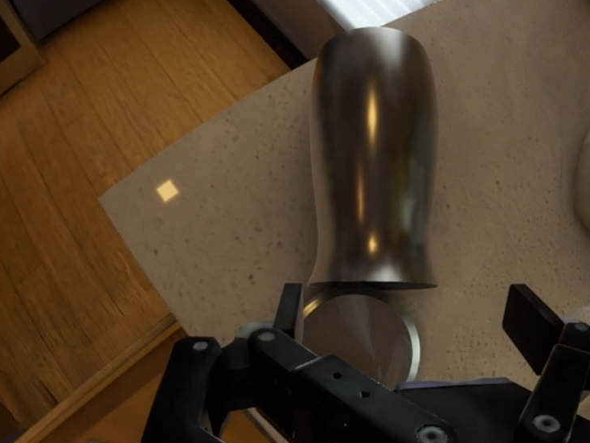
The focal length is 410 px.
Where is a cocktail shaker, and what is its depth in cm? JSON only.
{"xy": [372, 140], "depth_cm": 21.4}
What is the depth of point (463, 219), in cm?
30.6
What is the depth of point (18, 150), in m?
1.07
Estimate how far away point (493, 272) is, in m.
0.30
